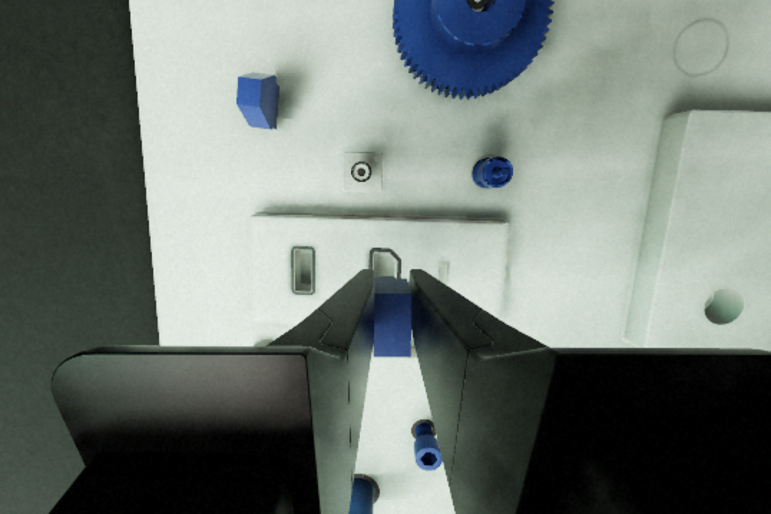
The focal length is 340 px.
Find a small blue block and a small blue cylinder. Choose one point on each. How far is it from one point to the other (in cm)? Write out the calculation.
Small blue block: at (261, 103), depth ≈ 12.7 cm
Small blue cylinder: at (499, 178), depth ≈ 14.2 cm
Offset across the image ≈ 9.8 cm
Depth offset = 14.2 - 12.7 = 1.5 cm
Straight-line distance = √(offset across the image² + depth offset²) = √(9.8² + 1.5²) = 9.9 cm
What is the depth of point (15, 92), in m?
0.16
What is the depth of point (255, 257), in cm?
15.5
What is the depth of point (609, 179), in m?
0.15
